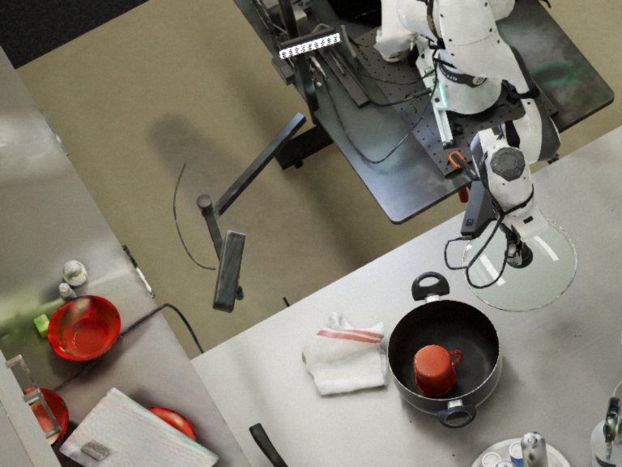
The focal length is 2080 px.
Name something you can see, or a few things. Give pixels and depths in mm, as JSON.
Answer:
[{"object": "red mug", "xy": [438, 379], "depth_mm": 4453}, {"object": "black pot", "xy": [411, 329], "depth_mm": 4566}, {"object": "red bowl", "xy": [87, 323], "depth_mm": 4733}, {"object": "white striped towel", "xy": [350, 370], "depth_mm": 4560}]

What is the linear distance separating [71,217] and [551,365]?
1198mm

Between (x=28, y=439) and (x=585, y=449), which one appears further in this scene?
(x=585, y=449)

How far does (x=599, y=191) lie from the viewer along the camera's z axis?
4718mm

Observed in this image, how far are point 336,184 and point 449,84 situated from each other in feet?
4.120

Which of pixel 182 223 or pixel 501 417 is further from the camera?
pixel 182 223

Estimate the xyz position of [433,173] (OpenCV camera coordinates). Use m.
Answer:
(0.281, -0.136, 4.763)

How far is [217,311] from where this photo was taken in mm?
5774

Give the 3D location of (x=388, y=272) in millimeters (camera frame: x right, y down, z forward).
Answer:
(175, 87, 4692)

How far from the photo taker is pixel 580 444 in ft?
14.440

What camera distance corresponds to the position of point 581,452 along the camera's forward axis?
439.2 cm

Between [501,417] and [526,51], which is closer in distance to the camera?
[501,417]

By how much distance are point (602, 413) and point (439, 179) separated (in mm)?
685

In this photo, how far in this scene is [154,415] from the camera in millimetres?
4553

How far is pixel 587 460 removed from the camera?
438.0 cm

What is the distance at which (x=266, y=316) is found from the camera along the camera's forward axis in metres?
5.743

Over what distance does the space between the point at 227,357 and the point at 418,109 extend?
74.6 cm

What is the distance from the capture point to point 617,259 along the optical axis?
462.0 cm
